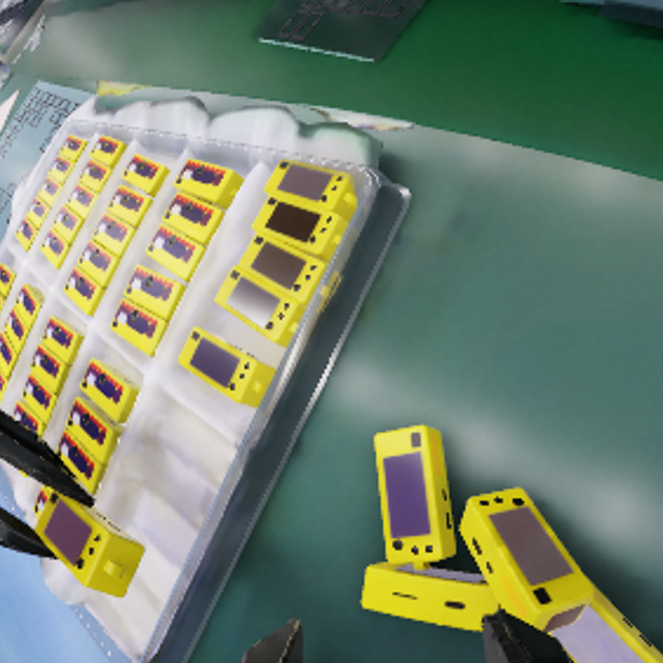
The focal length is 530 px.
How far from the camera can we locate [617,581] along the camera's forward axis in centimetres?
18.5

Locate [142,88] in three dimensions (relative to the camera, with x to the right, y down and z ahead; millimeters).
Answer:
(-217, -264, 527)

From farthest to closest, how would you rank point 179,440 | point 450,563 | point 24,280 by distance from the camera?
point 24,280
point 179,440
point 450,563

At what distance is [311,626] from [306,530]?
53mm

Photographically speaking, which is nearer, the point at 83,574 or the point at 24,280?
the point at 83,574

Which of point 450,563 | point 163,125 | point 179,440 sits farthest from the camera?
point 163,125

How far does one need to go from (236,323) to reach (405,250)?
0.117m

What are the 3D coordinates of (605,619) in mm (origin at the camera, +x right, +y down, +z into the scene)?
(100, 115, 167)

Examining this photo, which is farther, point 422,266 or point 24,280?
point 24,280

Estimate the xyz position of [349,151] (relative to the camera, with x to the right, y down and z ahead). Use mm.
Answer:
(10, -103, 293)

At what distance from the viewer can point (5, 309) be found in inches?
19.42

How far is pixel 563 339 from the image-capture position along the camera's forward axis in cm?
22.8

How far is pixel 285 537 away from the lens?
27.3 centimetres

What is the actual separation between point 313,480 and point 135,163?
0.313m

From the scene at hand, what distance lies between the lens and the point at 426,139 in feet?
0.986

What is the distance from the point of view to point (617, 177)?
232 mm

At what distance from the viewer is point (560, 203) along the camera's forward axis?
9.65 inches

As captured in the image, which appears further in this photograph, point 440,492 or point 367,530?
point 367,530

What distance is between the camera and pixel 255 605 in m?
0.270

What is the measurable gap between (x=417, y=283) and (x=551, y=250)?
2.83 inches

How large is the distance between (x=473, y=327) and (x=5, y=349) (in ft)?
1.447

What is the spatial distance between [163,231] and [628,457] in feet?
1.068

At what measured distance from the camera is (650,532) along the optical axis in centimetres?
18.4
